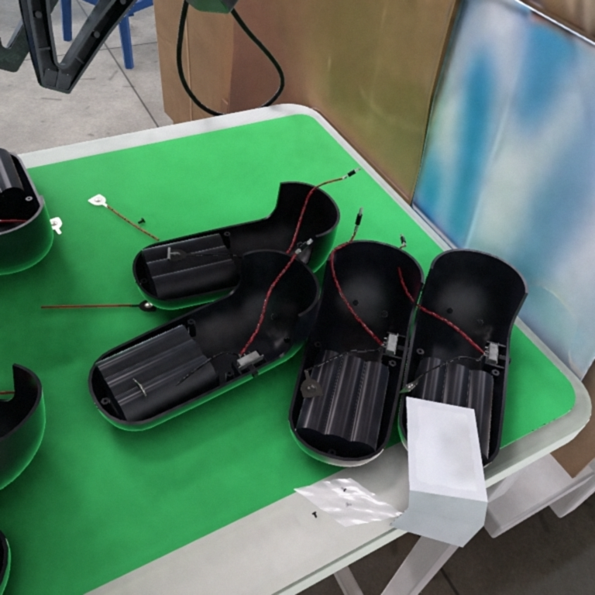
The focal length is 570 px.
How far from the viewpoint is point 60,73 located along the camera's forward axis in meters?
0.256

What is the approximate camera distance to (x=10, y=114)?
5.960 ft

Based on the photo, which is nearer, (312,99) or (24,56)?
(24,56)

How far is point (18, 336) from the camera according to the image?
346 mm

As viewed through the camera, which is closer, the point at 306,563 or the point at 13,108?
the point at 306,563

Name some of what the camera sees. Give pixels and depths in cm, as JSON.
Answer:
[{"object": "black power cable", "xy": [204, 108], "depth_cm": 53.4}, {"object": "black holder", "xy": [365, 301], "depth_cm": 37.8}, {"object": "white paper label", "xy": [431, 437], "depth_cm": 28.6}]

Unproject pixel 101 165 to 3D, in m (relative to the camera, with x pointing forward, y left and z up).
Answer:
(0.468, 0.162, 0.109)

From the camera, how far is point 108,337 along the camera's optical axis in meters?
0.351

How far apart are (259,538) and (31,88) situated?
6.735ft

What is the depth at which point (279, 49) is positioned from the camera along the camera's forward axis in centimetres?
59.4

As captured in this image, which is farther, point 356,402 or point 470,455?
point 356,402

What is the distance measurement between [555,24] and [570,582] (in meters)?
1.005

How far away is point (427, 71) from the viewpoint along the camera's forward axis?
396 millimetres

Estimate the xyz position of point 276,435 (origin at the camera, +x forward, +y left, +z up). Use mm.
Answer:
(316, 11, -77)

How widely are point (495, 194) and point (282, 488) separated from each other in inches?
9.25

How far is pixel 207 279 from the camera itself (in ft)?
1.167

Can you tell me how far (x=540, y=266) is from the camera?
36.4cm

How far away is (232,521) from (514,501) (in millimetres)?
248
